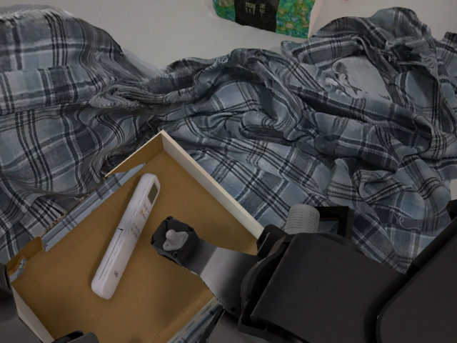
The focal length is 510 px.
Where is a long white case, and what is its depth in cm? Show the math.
Location: (131, 219)
Endpoints: (99, 295), (154, 174)
Size in the image = sqrt((154 - 99)**2 + (295 - 174)**2) = 133 px
True size ~ 14.2 cm
Depth = focal length * true size / size in the image = 510 * 14.2 / 133 = 54.5 cm
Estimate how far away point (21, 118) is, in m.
0.44
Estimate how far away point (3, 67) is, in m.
0.42
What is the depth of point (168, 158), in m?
0.63
